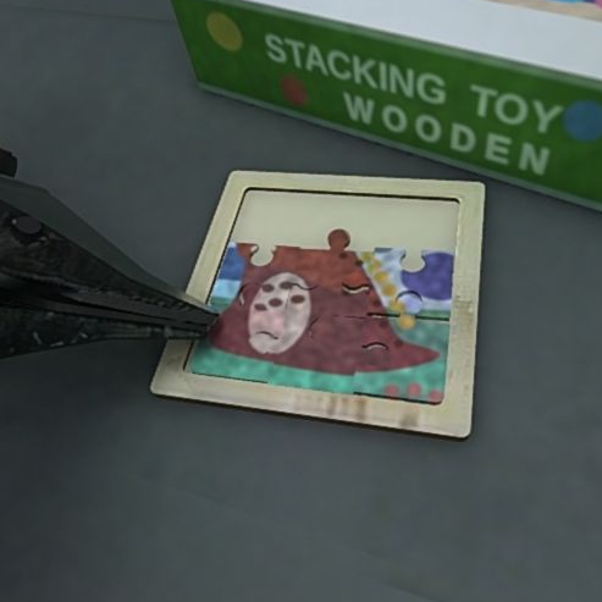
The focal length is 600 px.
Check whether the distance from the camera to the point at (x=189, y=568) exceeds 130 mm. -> yes
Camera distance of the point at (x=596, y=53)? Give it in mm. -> 197
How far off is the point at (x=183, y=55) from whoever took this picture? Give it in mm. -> 330
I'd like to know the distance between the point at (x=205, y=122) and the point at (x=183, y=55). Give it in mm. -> 62
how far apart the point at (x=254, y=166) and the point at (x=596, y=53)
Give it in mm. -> 143
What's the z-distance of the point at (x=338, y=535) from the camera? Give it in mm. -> 179
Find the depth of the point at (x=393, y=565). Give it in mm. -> 172
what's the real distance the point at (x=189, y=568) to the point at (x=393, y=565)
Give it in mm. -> 60
